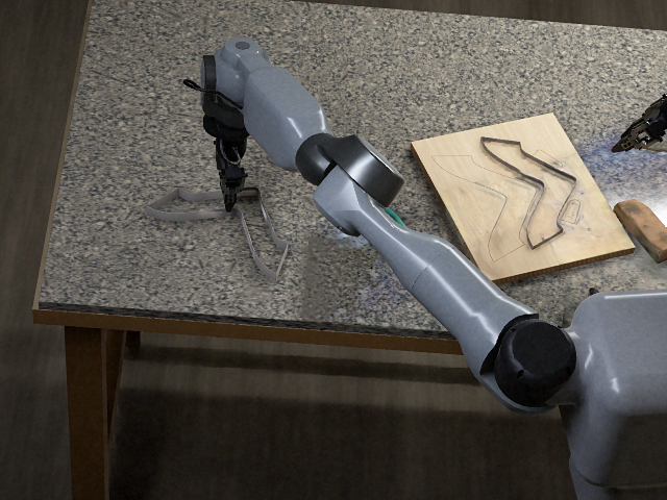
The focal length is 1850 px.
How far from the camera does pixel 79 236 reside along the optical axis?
117.21 inches

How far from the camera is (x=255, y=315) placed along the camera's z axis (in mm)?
2898

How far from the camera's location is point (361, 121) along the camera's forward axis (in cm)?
320.6

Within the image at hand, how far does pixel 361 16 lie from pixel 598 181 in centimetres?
56.1

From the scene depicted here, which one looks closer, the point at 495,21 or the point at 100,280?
the point at 100,280

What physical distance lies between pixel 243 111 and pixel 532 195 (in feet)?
1.893

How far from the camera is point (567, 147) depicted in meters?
3.180

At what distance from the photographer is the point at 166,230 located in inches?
118.15

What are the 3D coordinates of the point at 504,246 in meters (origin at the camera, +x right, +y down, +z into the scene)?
(0.280, -0.006, 3.015)

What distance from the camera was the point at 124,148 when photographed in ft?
10.227

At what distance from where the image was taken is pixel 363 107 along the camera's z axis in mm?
3229

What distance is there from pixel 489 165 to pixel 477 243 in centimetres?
18.3

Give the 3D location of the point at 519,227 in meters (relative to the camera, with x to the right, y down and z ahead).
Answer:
(0.306, -0.037, 3.045)

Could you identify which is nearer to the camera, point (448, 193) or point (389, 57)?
point (448, 193)

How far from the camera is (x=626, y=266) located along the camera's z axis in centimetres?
302.9

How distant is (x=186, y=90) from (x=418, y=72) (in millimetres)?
418

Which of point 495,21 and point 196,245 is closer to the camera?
point 196,245
